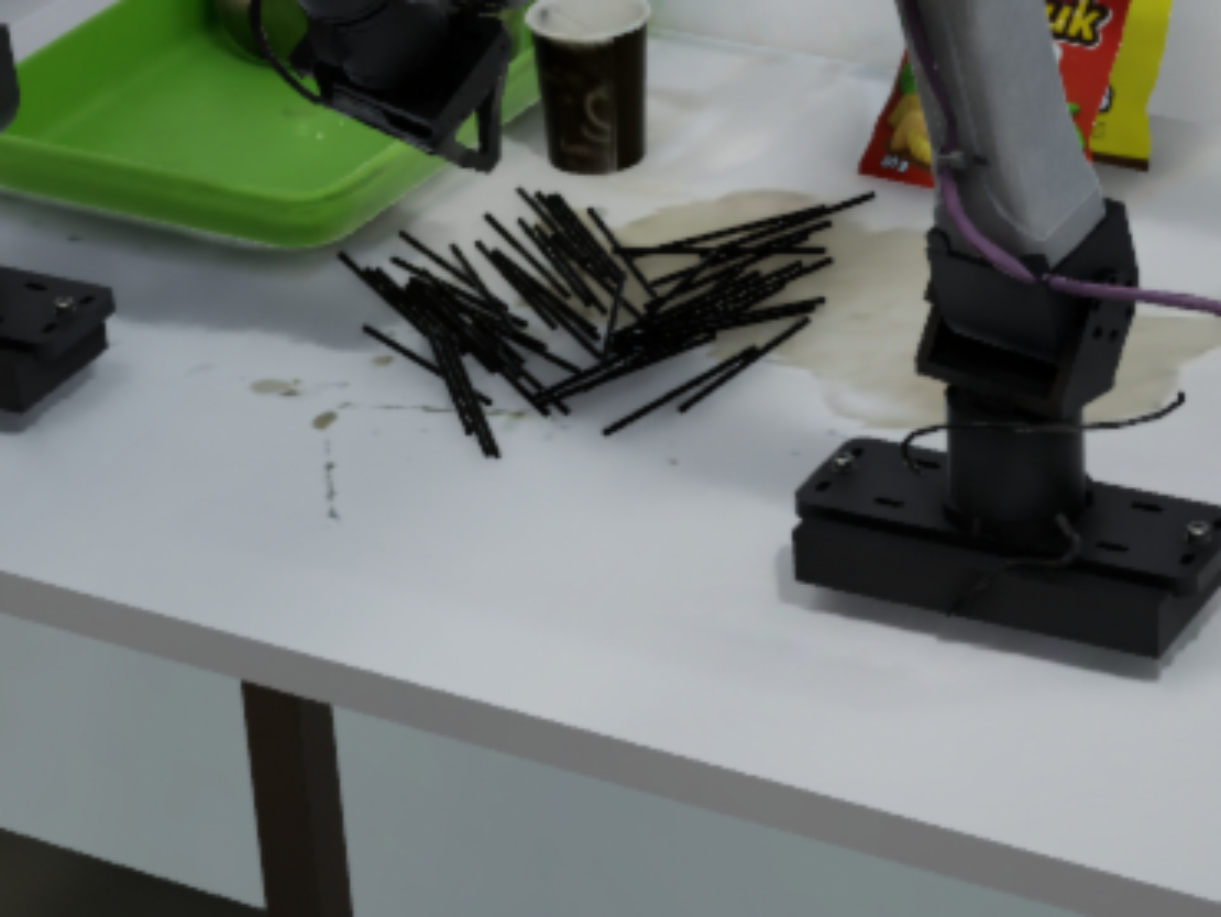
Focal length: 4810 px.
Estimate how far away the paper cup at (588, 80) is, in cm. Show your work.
Actual size ≈ 6.0 cm
Endpoints: (538, 80), (645, 80)
Size in pixels = 645 - 538 = 107 px
Distance from the camera = focal length · actual size / size in pixels = 4810 · 6.0 / 107 = 269.7 cm
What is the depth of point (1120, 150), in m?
2.635
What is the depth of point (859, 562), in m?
2.211
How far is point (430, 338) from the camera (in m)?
2.512
